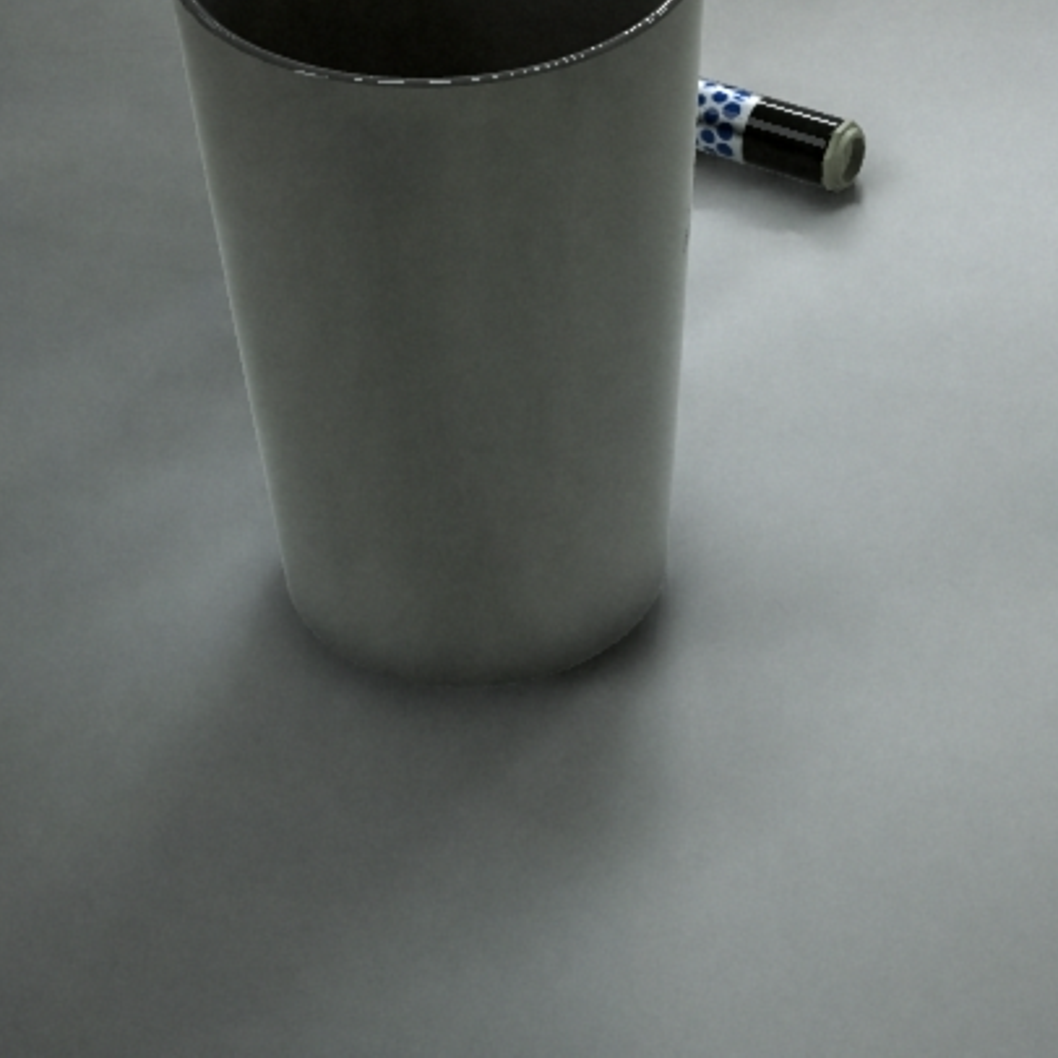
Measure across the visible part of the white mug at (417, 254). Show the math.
True span ≈ 7.5 cm
Edge pixels: (221, 254), (687, 254)
Span in pixels = 687 − 221 = 466 px
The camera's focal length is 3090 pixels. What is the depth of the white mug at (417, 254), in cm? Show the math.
Depth = focal length × true span / span in pixels = 3090 × 7.5 / 466 = 49.7 cm
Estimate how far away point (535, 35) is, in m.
0.536
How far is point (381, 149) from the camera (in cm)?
46.0
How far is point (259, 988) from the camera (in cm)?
48.4
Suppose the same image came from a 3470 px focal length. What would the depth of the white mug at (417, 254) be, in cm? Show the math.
Depth = focal length × true span / span in pixels = 3470 × 7.5 / 466 = 55.8 cm
